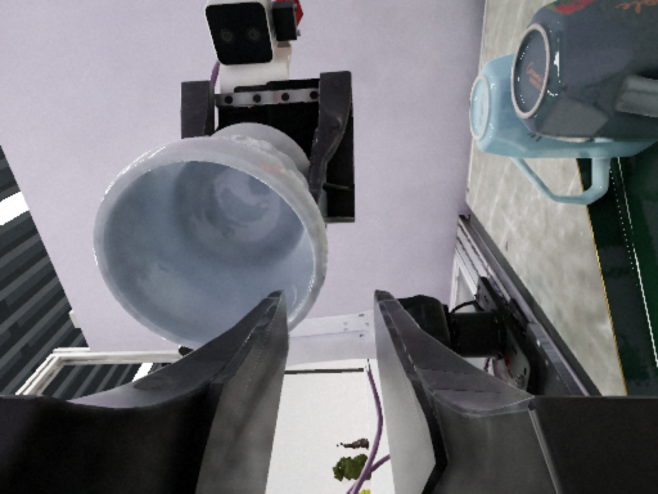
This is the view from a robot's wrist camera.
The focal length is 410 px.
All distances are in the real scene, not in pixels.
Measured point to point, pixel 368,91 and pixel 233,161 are 624 millimeters apart.
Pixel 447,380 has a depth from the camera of 77 millimeters.
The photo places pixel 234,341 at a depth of 99 millimeters.
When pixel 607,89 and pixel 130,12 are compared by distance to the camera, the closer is pixel 607,89.
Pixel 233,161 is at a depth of 135 millimeters.
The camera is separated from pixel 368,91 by 704 millimeters.
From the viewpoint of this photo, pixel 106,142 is 756 millimeters away.
